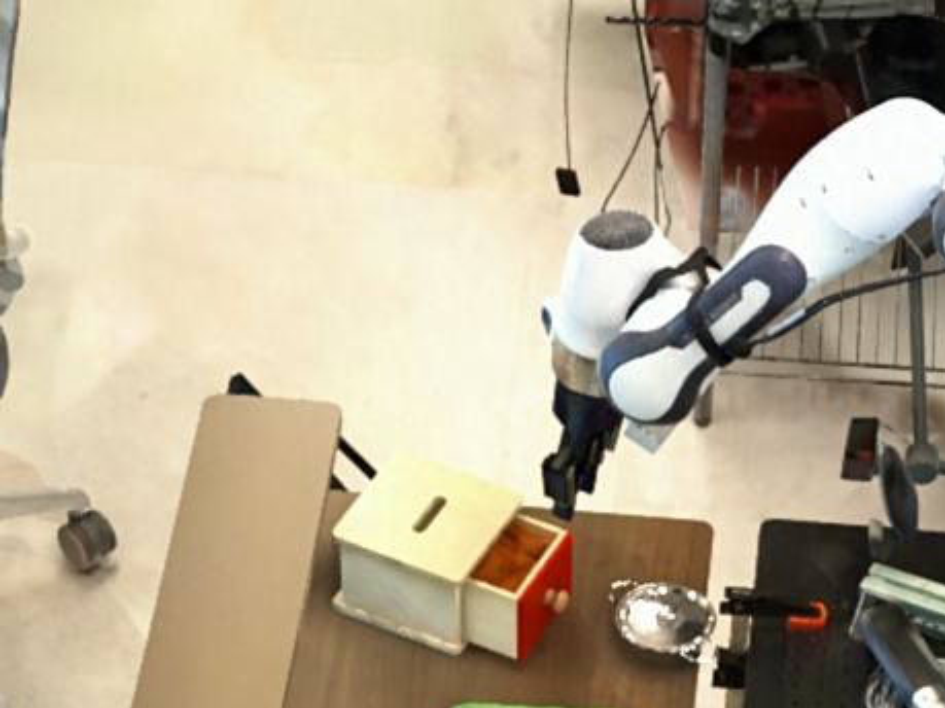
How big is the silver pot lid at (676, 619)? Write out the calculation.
Physical span ~ 9.8 cm
Opposite edges: (621, 619), (715, 619)
Apparent span = 715 - 621 = 94 px
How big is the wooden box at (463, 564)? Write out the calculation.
Physical span ~ 24.6 cm
Opposite edges: (342, 519), (565, 603)
Apparent span = sqrt((565 - 342)**2 + (603 - 519)**2) = 238 px
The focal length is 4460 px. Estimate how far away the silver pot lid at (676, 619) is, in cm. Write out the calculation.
Depth = focal length * physical span / apparent span = 4460 * 9.8 / 94 = 465.0 cm
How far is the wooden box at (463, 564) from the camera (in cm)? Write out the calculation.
Depth = focal length * physical span / apparent span = 4460 * 24.6 / 238 = 461.0 cm
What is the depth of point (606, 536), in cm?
475.2
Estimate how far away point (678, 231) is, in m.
6.223
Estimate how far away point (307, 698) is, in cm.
457.2
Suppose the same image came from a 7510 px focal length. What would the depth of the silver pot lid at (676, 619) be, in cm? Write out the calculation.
Depth = focal length * physical span / apparent span = 7510 * 9.8 / 94 = 783.0 cm
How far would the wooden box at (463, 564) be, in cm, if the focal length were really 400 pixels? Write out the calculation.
Depth = focal length * physical span / apparent span = 400 * 24.6 / 238 = 41.3 cm
